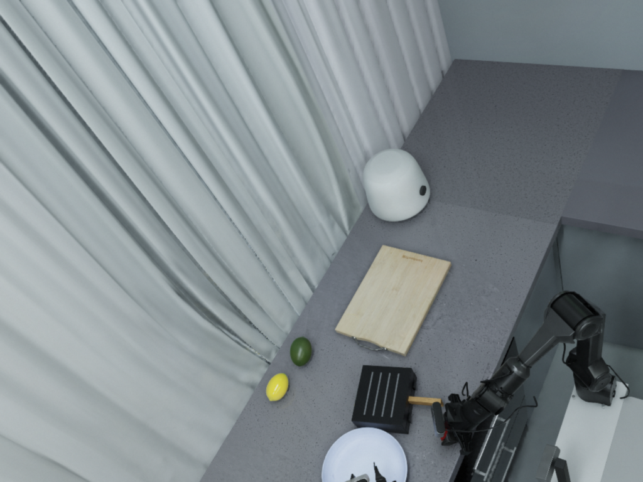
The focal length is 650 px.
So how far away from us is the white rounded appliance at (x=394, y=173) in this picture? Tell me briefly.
Roughly 197 centimetres from the viewpoint.

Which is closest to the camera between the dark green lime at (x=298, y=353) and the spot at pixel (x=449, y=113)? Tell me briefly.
Pretty sure it's the dark green lime at (x=298, y=353).

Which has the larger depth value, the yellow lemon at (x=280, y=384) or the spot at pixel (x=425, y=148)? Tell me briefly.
That's the spot at pixel (x=425, y=148).

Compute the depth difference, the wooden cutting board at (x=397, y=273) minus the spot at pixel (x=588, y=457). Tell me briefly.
By about 38 centimetres.

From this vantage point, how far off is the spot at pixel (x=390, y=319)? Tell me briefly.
Somewhere near 185 centimetres.

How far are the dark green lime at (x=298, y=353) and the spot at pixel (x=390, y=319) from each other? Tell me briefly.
I get 28 centimetres.

